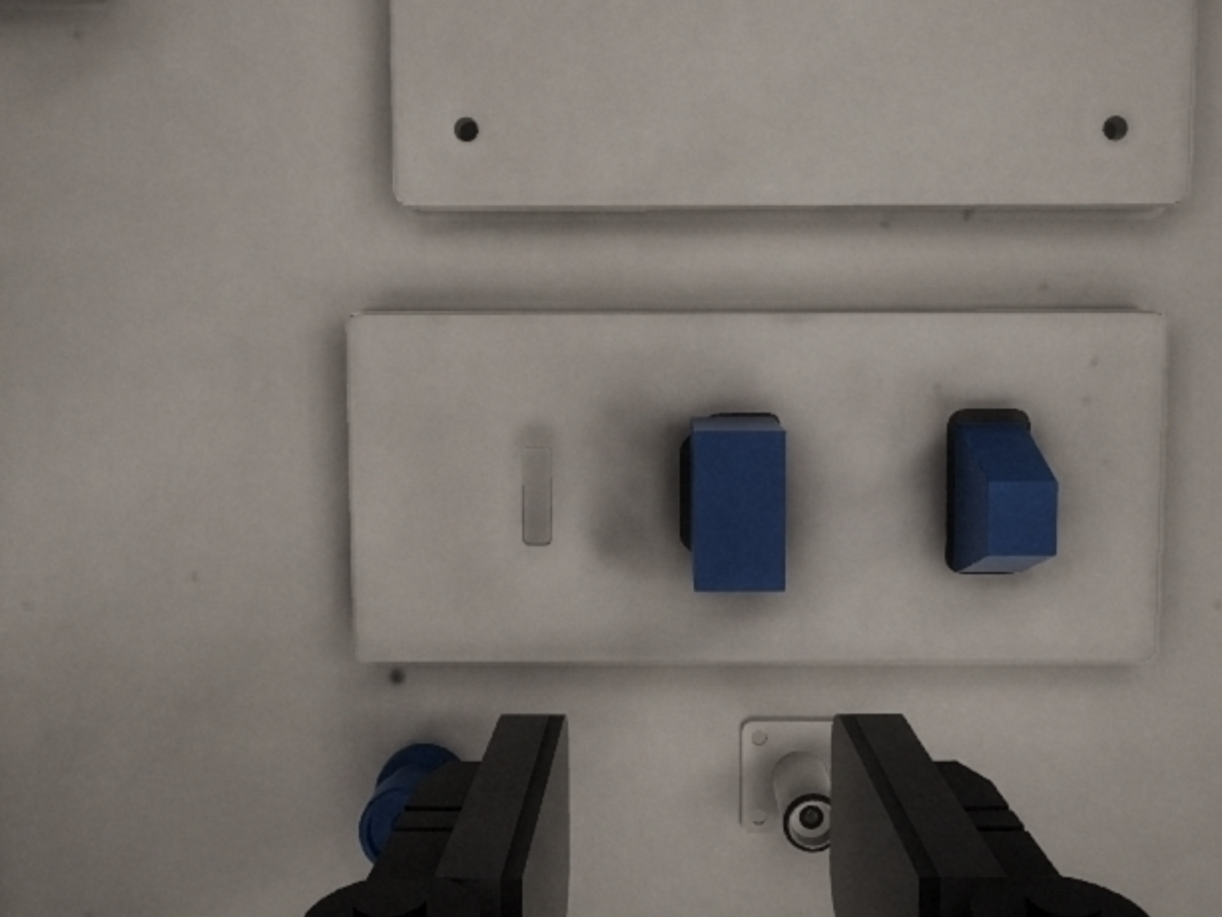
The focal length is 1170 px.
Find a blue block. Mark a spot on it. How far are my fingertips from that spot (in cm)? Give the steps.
Where the fingertips would meet: at (702, 831), depth ≈ 11.8 cm
Blue block: at (989, 491), depth ≈ 15.0 cm
Forward = object depth - fingertip depth = 15.0 - 11.8 = 3.2 cm
Right of the fingertips ≈ 3.8 cm
Down from the fingertips ≈ -3.1 cm
Total distance = sqrt(forward^2 + right^2 + down^2) = sqrt(3.2^2 + 3.8^2 + (-3.1)^2) = 5.9 cm
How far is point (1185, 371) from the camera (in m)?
0.175
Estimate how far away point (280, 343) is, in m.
0.175
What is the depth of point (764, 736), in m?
0.178
